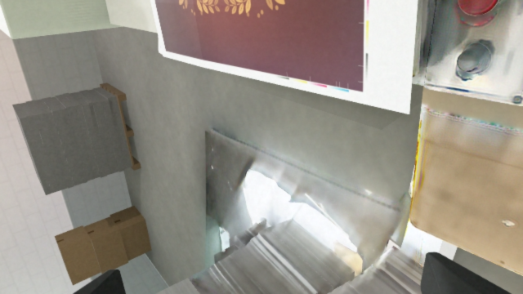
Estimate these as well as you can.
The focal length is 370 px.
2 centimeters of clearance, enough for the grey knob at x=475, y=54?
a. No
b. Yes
a
